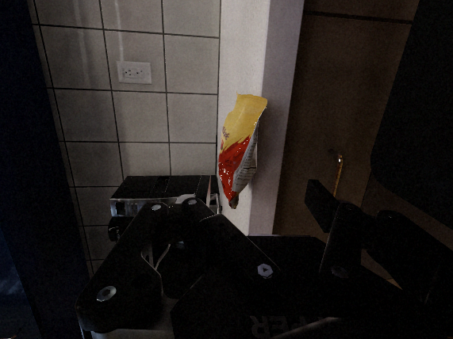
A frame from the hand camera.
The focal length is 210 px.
whats the distance gripper tips -> pixel column 297, row 3
A) 0.10 m
B) 0.36 m
C) 0.19 m
Answer: C) 0.19 m
